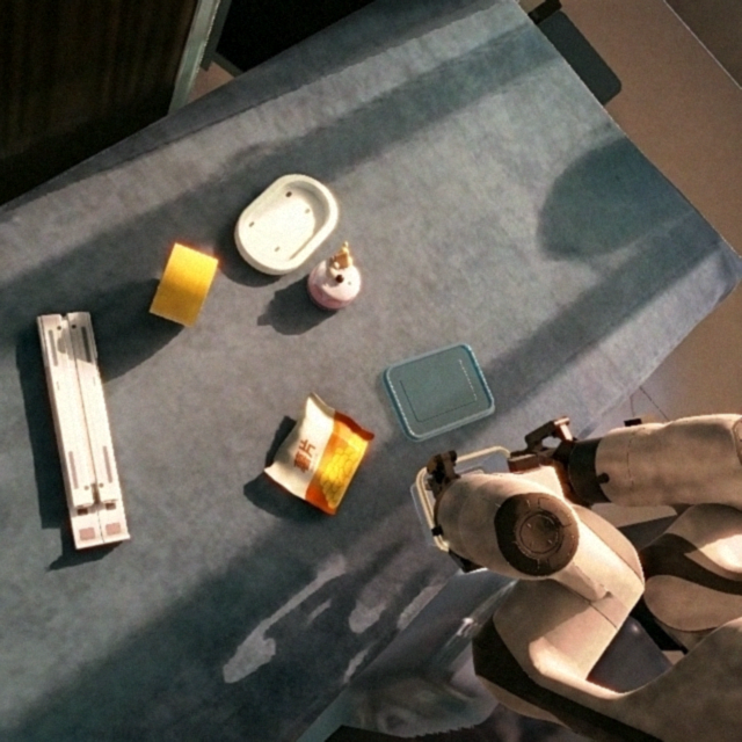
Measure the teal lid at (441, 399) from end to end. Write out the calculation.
True size: about 11.0 cm
Edge pixels: (423, 353), (452, 428)
Apparent size = sqrt((452 - 423)^2 + (428 - 353)^2) = 80 px
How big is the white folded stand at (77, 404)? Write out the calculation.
True size: about 26.9 cm
Edge pixels: (62, 316), (102, 543)
Apparent size = sqrt((102 - 62)^2 + (543 - 316)^2) = 230 px
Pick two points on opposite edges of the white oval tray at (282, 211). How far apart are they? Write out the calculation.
True size: about 10.2 cm
Edge pixels: (258, 197), (312, 251)
Apparent size = sqrt((312 - 258)^2 + (251 - 197)^2) = 76 px
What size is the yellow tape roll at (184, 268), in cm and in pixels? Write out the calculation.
True size: about 8.8 cm
Edge pixels: (171, 319), (197, 251)
Apparent size = sqrt((197 - 171)^2 + (319 - 251)^2) = 73 px
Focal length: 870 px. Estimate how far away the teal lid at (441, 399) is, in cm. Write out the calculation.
Depth = focal length * true size / apparent size = 870 * 11.0 / 80 = 119.6 cm
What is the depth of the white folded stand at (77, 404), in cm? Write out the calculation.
Depth = focal length * true size / apparent size = 870 * 26.9 / 230 = 101.8 cm
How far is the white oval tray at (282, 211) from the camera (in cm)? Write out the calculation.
Depth = focal length * true size / apparent size = 870 * 10.2 / 76 = 116.8 cm
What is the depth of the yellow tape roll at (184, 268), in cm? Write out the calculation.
Depth = focal length * true size / apparent size = 870 * 8.8 / 73 = 104.9 cm
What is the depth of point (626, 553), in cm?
77.8
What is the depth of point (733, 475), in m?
0.823
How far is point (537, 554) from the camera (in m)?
0.722
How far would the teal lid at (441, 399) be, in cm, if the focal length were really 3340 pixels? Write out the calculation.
Depth = focal length * true size / apparent size = 3340 * 11.0 / 80 = 459.2 cm
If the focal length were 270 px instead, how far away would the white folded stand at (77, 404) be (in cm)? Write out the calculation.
Depth = focal length * true size / apparent size = 270 * 26.9 / 230 = 31.6 cm
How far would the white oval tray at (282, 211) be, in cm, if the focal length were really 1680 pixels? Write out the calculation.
Depth = focal length * true size / apparent size = 1680 * 10.2 / 76 = 225.5 cm
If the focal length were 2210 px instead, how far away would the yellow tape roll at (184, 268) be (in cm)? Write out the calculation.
Depth = focal length * true size / apparent size = 2210 * 8.8 / 73 = 266.4 cm
